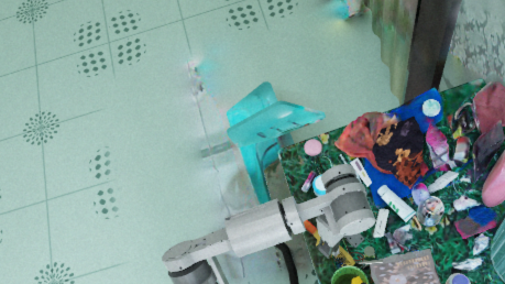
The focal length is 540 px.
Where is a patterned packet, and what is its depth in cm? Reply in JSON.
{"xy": [416, 268], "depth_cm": 128.8}
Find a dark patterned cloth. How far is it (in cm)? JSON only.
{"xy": [404, 143], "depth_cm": 139.9}
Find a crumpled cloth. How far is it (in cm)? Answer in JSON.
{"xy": [354, 139], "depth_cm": 144.9}
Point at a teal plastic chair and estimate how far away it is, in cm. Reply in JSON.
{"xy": [259, 127], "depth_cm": 151.1}
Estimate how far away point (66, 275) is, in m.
2.249
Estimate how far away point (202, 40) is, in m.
2.677
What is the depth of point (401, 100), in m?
2.248
